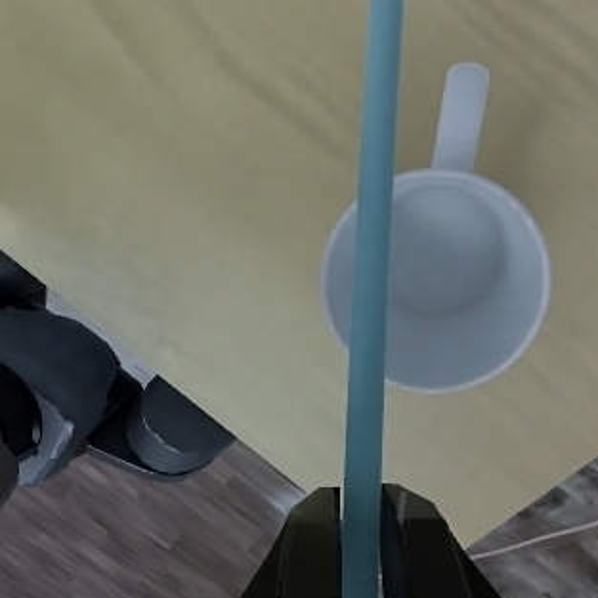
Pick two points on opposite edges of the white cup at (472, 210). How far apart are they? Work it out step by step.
Actual span ≈ 13.4 cm
Endpoints: (465, 387), (479, 65)
Apparent span = √((479 - 465)² + (387 - 65)²) = 322 px
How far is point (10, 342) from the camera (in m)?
0.371
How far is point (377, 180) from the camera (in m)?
0.095
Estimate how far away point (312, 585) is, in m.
0.062
